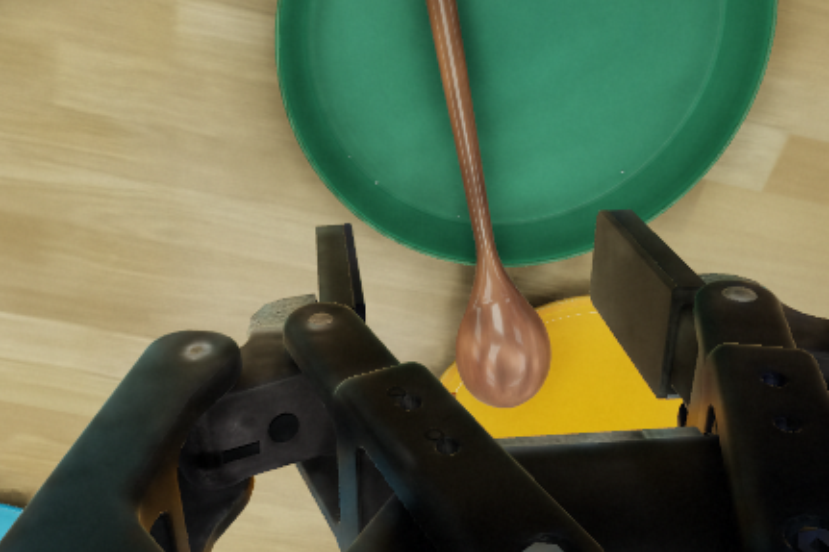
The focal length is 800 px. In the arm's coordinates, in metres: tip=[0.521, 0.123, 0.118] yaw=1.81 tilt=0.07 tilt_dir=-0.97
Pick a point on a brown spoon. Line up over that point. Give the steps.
Brown spoon: pixel (497, 362)
Where the gripper would land: (416, 63)
Error right in the picture ≈ 0.033 m
Error up in the picture ≈ -0.122 m
Picture right, in the arm's axes = (cos(yaw), sin(yaw)) = (cos(1.81), sin(1.81)) = (-0.237, 0.972)
Picture up, in the arm's axes = (-sin(yaw), cos(yaw)) = (-0.972, -0.237)
Move = error right × picture right + error up × picture up = 0.033 × (-0.237, 0.972) + (-0.122) × (-0.972, -0.237) = (0.111, 0.061) m
Goal = tip + move = (0.521, 0.123) + (0.111, 0.061) = (0.632, 0.184) m
Length of the move = √(0.111² + 0.061²) = 0.127 m
Lined up already (within 0.02 m)? 0.127 ≥ 0.02, so no
